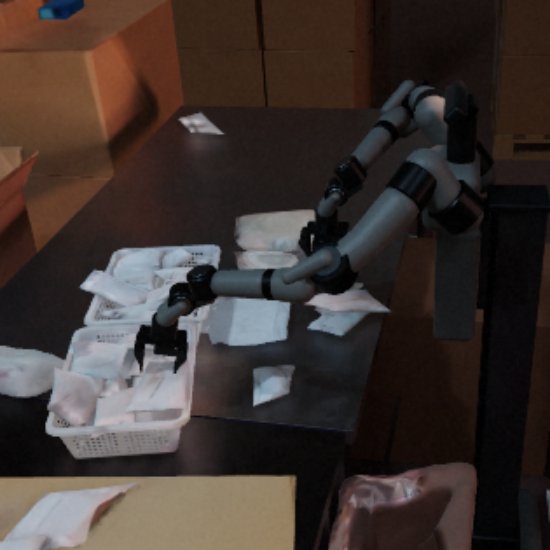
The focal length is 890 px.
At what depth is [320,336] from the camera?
2296 millimetres

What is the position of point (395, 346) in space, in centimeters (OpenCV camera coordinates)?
(37.5, 22.3, 275.8)

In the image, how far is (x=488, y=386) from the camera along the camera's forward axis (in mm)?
2091

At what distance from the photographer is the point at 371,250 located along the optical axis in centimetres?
170.0

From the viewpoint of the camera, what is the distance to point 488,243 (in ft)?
6.23

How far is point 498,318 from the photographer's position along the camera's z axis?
6.539 feet

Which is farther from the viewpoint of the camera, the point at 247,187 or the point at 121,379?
the point at 247,187

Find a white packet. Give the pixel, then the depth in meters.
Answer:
(61,522), 1.727 meters

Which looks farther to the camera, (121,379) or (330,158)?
(330,158)

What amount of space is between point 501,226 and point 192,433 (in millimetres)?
814

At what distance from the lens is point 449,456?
9.592ft

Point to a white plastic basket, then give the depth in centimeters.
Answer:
(168, 425), 184.4 centimeters

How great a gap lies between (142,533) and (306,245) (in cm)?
83.6

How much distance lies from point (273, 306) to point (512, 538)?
34.44 inches

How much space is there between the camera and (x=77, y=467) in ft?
6.28

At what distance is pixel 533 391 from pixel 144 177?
1.58m

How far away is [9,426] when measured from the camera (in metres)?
2.05

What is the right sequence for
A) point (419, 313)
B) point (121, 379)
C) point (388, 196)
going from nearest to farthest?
point (388, 196)
point (121, 379)
point (419, 313)

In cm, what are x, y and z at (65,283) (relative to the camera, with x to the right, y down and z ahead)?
(-61.7, 2.6, 263.5)
